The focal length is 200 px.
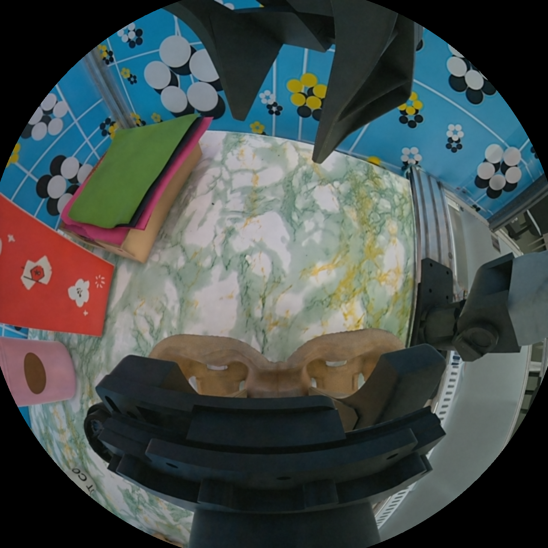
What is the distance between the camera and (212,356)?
129mm

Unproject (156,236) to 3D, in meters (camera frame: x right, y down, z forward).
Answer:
(-0.165, -0.052, 0.244)

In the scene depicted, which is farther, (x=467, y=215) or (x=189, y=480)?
(x=467, y=215)

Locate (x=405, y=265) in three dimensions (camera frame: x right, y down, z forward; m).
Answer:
(0.185, -0.012, 0.239)

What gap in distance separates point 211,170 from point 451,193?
49.8cm

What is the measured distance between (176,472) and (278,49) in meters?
0.221

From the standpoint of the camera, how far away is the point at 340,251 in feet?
0.792

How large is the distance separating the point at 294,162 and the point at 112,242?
0.942 ft

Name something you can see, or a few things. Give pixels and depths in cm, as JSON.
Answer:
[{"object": "green sheet", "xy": [150, 145], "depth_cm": 21.3}]

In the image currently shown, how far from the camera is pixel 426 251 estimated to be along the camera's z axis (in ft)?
0.803

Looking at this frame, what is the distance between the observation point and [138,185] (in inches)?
7.51

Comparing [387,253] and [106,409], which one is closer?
[106,409]

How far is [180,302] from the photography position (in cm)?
22.0

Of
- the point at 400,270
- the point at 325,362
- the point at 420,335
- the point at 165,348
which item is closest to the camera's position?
the point at 165,348

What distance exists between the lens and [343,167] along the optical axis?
28.5 cm

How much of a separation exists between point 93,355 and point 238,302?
0.250 m

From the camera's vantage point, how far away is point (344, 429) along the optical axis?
0.062 meters

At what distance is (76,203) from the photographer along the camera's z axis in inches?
7.58
